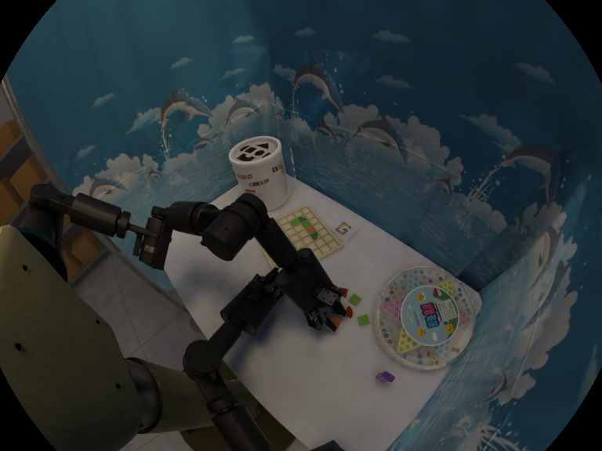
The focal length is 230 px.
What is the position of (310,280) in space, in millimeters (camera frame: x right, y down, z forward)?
(17, 107, 435)

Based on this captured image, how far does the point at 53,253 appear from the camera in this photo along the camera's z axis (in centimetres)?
21.5

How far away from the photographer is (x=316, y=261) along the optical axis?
44.6 cm

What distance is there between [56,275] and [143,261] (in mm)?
256

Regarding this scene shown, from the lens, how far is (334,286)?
1.612ft

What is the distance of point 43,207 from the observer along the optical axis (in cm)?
27.1

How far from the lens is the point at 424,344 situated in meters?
0.441

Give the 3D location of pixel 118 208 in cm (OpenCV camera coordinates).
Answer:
(-41.2, -3.8, 40.3)

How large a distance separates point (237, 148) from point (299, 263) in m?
0.525

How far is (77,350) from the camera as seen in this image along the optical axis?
14.0cm

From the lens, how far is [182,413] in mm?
292

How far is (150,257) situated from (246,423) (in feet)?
1.297

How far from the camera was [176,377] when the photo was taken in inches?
13.66

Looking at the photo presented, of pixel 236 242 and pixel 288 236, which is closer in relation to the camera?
pixel 236 242

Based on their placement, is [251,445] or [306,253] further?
[306,253]

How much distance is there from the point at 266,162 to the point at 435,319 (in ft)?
2.137
